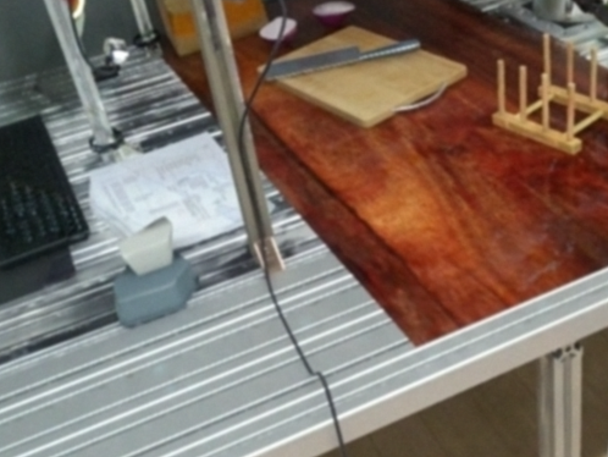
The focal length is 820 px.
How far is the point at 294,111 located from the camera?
141.9 cm

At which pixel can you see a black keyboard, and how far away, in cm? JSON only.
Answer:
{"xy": [12, 159], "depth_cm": 140.7}

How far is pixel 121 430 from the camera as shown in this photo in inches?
35.23

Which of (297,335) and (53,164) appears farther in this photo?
(53,164)

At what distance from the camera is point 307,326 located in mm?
969

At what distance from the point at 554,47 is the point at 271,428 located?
3.066ft

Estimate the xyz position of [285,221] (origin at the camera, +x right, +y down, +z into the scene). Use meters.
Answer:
(-0.026, -0.010, 1.155)

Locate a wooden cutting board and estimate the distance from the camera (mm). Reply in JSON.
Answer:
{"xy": [370, 89], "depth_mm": 1398}

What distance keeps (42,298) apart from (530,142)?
2.372ft

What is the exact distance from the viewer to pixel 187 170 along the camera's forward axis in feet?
4.29

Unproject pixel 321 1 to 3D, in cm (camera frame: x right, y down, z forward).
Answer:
(4.0, -51.1, 183.7)

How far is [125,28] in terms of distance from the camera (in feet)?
5.98

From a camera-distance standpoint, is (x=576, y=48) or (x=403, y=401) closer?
(x=403, y=401)

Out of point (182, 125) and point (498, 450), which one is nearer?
point (182, 125)

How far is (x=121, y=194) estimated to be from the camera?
1279 mm

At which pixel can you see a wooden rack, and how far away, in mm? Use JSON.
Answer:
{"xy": [513, 125], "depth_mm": 1229}

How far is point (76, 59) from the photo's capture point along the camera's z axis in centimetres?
128.2

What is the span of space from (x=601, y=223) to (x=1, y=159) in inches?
38.39

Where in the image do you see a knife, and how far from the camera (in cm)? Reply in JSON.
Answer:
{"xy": [316, 62], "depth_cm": 151.2}

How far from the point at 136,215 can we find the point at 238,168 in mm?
274

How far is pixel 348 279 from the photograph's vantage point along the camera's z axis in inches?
40.37
